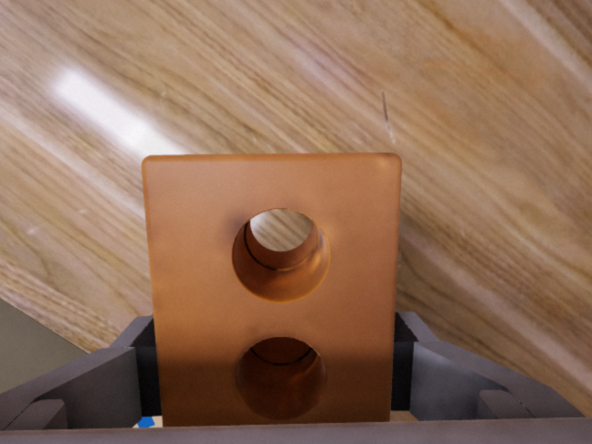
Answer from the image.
Along the camera's viewing axis, the orange-brown block at (237, 345) is 0.071 m out.
The spot at pixel (291, 222) is at a depth of 0.239 m.
The distance between the lens and the spot at pixel (96, 310) is 0.233 m.
The camera sees the spot at pixel (83, 79) at a depth of 0.209 m.
The spot at pixel (65, 40) sits 0.204 m from the camera.
From where the picture was taken, the spot at pixel (86, 373) is about 0.062 m away.
The distance between the lens and the spot at pixel (555, 333) is 0.277 m.
